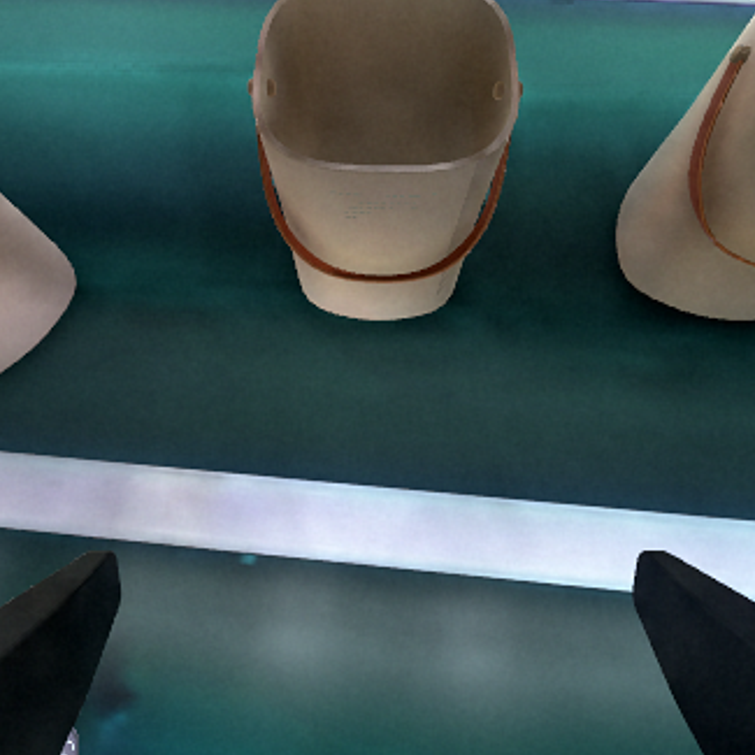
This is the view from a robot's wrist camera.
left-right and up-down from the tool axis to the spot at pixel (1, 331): left 7.8 inches and down 0.6 inches
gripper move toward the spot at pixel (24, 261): left 7.1 inches, up 0.9 inches and forward 8.3 inches
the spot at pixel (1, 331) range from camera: 11.6 inches
